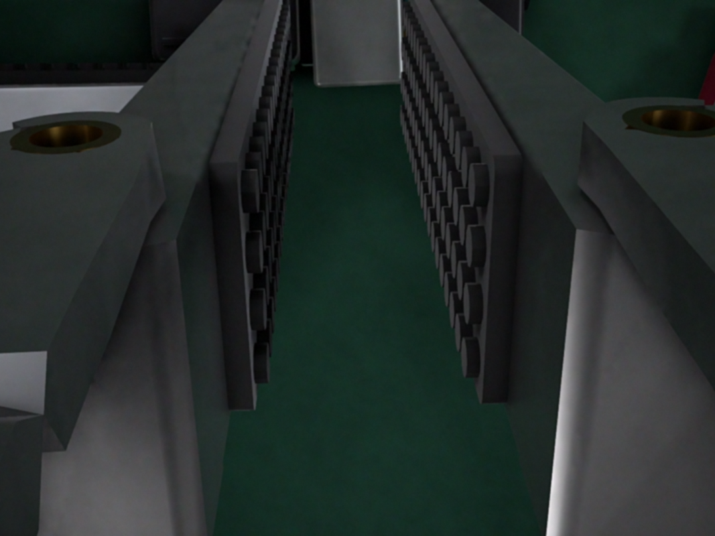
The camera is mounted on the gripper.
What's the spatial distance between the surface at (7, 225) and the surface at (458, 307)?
roughly 4.6 cm

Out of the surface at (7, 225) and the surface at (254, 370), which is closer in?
The surface at (7, 225) is closer.

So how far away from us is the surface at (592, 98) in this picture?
Roughly 7.3 cm.

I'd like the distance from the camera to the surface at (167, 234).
Looks like 5.0 cm.

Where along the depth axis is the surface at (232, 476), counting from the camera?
The camera is 18.9 cm from the surface at (232, 476).

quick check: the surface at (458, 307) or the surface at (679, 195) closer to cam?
The surface at (679, 195).

